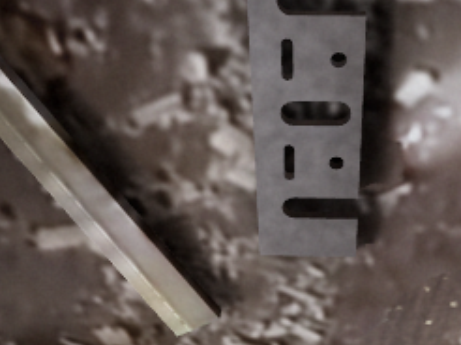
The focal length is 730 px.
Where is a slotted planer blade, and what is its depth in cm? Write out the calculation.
Location: (323, 81)
Edges: (251, 89), (363, 89)
Size in the image = 363 − 251 = 112 px
Actual size ≈ 2.5 cm
Depth = focal length × actual size / size in the image = 730 × 2.5 / 112 = 16.3 cm
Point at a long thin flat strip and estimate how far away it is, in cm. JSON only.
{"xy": [32, 139], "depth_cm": 16.9}
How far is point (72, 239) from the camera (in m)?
0.190
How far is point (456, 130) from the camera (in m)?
0.169
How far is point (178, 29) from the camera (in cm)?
15.7
